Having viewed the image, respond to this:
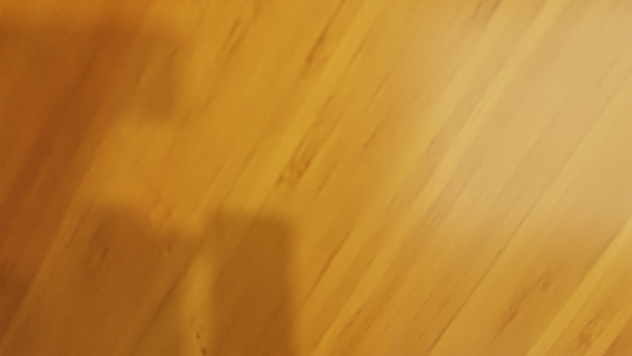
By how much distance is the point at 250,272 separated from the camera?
0.141m

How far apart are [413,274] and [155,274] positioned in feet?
0.264

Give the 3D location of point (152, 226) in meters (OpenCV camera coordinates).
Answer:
(-0.050, 0.015, 0.137)

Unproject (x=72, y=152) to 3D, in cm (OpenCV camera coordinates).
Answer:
(-7.2, -0.8, 13.2)

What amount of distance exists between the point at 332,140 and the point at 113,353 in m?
0.098

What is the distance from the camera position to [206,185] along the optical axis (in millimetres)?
135

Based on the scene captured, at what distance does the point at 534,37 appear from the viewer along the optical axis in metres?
0.130

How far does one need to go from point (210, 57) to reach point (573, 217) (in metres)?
0.120

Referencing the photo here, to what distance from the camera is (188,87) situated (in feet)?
0.426

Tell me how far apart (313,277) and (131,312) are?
0.058 metres

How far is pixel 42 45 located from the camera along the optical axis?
0.127m

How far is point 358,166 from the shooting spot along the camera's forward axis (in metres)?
0.135

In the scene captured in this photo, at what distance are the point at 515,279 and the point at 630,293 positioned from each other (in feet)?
0.125

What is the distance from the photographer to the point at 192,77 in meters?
0.129

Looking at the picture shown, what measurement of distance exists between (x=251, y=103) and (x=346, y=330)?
0.254ft

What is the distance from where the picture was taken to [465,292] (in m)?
0.144

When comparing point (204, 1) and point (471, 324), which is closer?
point (204, 1)

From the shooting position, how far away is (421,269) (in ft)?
0.465

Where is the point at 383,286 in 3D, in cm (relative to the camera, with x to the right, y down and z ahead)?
(2.1, 3.4, 14.3)
